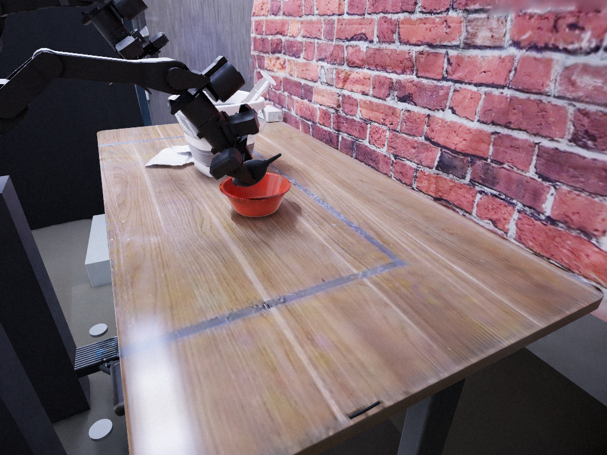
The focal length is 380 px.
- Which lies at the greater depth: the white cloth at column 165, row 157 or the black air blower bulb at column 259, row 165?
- the white cloth
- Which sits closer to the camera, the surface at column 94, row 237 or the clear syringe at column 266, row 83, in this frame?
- the clear syringe at column 266, row 83
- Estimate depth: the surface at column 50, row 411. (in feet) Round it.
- 4 feet
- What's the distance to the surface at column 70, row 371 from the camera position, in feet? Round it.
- 4 feet
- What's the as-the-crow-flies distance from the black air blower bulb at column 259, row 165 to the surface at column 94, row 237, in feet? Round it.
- 6 feet
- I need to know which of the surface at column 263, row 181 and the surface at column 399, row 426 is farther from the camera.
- the surface at column 399, row 426
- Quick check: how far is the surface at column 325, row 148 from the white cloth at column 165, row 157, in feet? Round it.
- 2 feet
